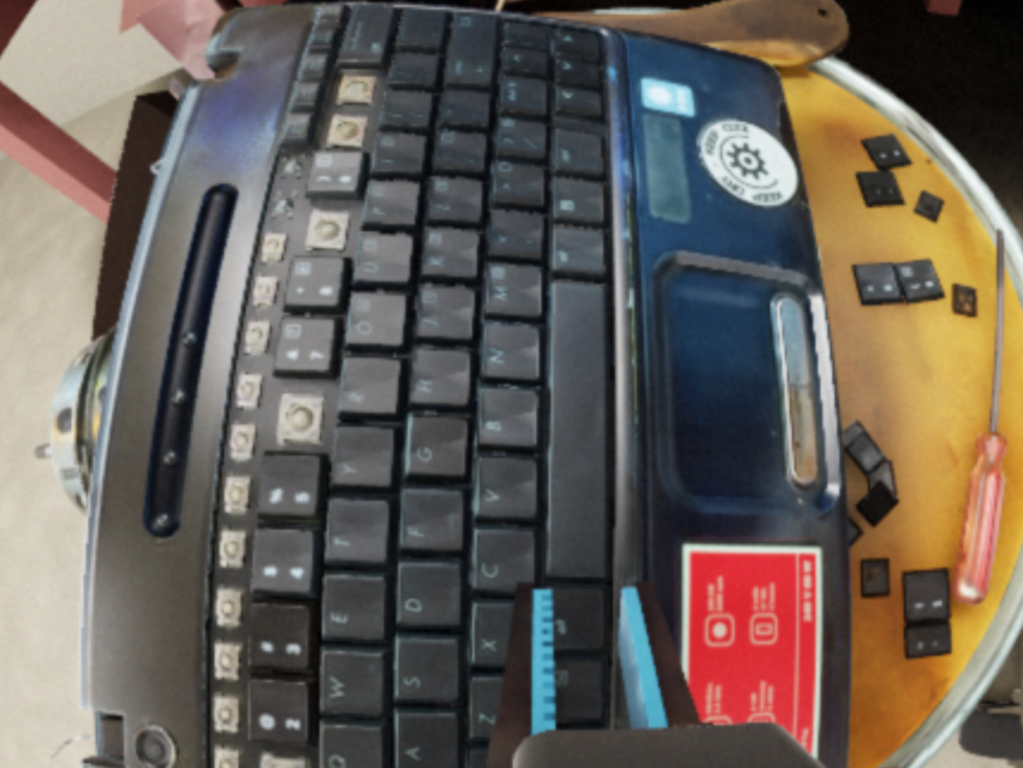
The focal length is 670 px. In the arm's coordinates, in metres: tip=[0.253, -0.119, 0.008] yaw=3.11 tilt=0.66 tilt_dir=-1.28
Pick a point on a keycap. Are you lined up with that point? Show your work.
Keycap: at (933, 597)
Where the gripper would land, going straight down: (600, 616)
Gap right in the picture ≈ 0.109 m
Gap up in the picture ≈ 0.002 m
Picture right, in the arm's axes = (cos(yaw), sin(yaw)) = (cos(3.11), sin(3.11)) = (-1.000, 0.032)
Picture up, in the arm's axes = (-sin(yaw), cos(yaw)) = (-0.032, -1.000)
Move = gap right * picture right + gap up * picture up = 0.109 * (-1.000, 0.032) + 0.002 * (-0.032, -1.000) = (-0.109, 0.001) m
Target = tip + move = (0.253, -0.119) + (-0.109, 0.001) = (0.144, -0.118) m
Distance to move = sqrt((-0.109)^2 + 0.001^2) = 0.109 m
Lined up (within 0.02 m)? 0.109 >= 0.02, so no
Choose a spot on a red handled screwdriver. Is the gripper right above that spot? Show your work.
Red handled screwdriver: at (971, 547)
Where the gripper would land, going straight down: (600, 616)
Gap right in the picture ≈ 0.120 m
Gap up in the picture ≈ 0.018 m
Picture right, in the arm's axes = (cos(yaw), sin(yaw)) = (cos(3.11), sin(3.11)) = (-1.000, 0.032)
Picture up, in the arm's axes = (-sin(yaw), cos(yaw)) = (-0.032, -1.000)
Move = gap right * picture right + gap up * picture up = 0.120 * (-1.000, 0.032) + 0.018 * (-0.032, -1.000) = (-0.121, -0.014) m
Target = tip + move = (0.253, -0.119) + (-0.121, -0.014) = (0.132, -0.133) m
Distance to move = sqrt((-0.121)^2 + (-0.014)^2) = 0.122 m
Lined up (within 0.02 m)? 0.122 >= 0.02, so no
